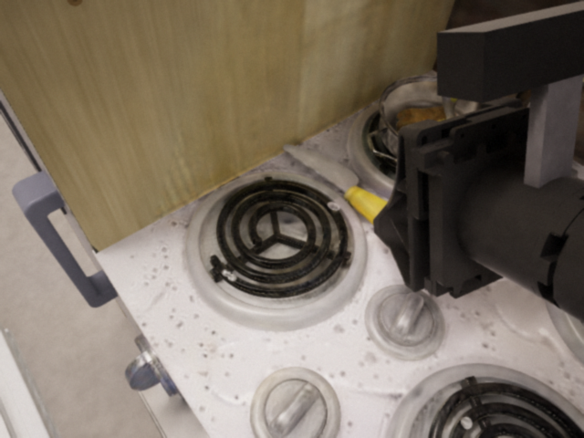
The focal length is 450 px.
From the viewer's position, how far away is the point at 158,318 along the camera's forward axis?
0.997 feet

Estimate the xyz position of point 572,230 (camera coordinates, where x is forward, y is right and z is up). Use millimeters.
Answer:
(180, 111, -5)

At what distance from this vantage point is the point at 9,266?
100.9cm

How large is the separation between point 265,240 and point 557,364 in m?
0.21

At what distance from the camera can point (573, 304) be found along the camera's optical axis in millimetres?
182

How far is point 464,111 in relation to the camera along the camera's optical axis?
0.40 meters

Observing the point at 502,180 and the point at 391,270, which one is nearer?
the point at 502,180

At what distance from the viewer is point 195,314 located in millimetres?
307

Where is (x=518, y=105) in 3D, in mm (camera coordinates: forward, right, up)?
(253, 127, 64)

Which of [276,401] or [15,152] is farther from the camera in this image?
[15,152]

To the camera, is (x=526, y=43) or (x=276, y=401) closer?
(x=526, y=43)

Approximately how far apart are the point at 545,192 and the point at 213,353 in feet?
0.69

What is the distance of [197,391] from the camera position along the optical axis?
27.6 centimetres

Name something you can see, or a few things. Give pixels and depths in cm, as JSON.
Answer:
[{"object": "panel knob", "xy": [143, 379], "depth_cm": 33.8}, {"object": "knife", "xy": [329, 169], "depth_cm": 37.9}, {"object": "stove knob", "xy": [414, 328], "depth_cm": 29.3}]

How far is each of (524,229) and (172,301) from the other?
22.3cm

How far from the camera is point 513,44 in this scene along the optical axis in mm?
166

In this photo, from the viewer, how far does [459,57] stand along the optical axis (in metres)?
0.17

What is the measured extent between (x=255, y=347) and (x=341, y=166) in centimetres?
17.0
